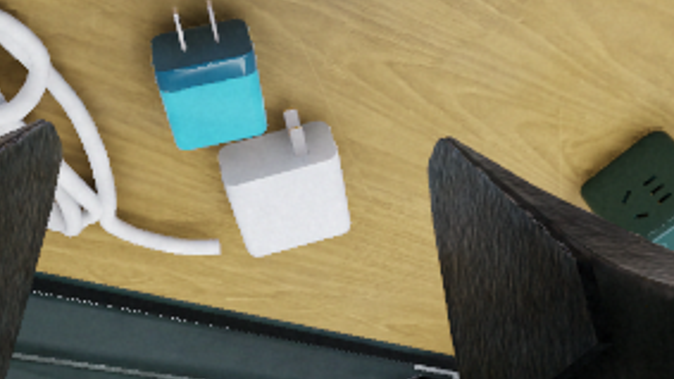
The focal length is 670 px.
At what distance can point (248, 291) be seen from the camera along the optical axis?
395 millimetres

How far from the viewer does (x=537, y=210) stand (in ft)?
0.335

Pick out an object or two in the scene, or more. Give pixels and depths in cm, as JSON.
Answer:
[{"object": "white square charger plug", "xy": [265, 196], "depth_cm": 29.8}, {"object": "small blue charger plug", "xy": [203, 67], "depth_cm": 24.0}]

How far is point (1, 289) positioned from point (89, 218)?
0.196 metres

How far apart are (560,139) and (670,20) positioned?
7.8cm

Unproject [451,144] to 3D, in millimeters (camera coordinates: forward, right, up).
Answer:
(136, 22, 9)

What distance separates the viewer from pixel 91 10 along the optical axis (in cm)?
24.1

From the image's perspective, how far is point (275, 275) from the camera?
1.279 feet

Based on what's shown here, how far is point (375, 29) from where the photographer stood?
0.282m

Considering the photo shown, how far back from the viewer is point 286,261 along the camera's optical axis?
0.383m

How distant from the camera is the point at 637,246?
0.298 feet

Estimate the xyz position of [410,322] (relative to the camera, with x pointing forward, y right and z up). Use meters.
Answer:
(0.467, 0.048, -0.090)

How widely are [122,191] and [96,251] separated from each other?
1.78 inches

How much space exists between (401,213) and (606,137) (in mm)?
118

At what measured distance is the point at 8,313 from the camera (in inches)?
4.78
